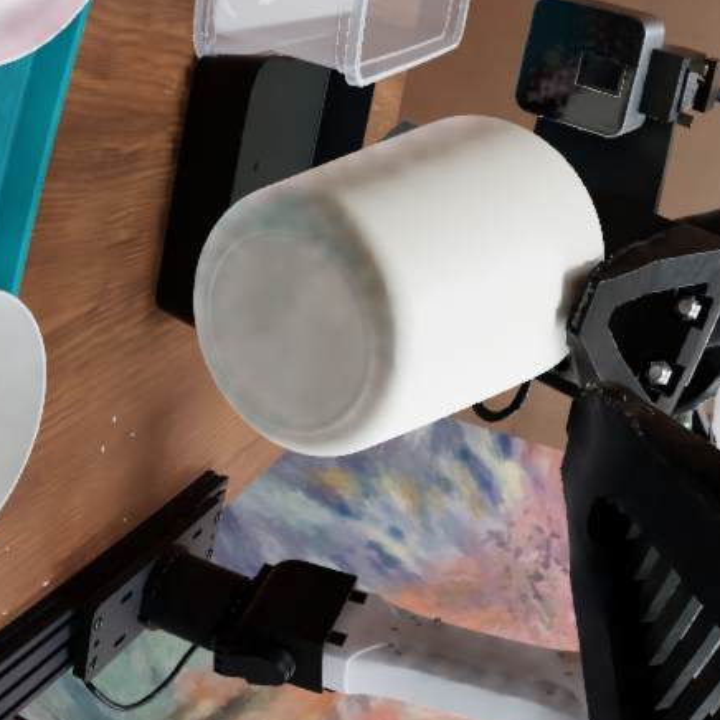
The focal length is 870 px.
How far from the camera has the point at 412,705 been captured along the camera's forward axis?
126.1 cm

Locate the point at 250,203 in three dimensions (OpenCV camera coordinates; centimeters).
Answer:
(-2.2, -3.1, 17.2)

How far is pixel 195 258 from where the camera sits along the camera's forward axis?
52.9 cm

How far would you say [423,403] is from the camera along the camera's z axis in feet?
0.569

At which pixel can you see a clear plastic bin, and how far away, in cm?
(329, 15), 45.6 cm

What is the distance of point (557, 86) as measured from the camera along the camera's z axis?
0.278 metres

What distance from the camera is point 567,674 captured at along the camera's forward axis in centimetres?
53.6

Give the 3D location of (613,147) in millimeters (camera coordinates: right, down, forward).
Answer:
(92, -73, 298)

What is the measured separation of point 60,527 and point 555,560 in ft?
2.533

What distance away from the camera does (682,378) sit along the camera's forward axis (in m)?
0.253

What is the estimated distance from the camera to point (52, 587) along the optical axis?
542 mm

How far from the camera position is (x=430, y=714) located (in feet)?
4.123

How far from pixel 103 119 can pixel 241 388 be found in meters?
0.296

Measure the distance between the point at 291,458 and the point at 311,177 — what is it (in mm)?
1050

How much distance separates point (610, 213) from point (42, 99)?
24.6 cm
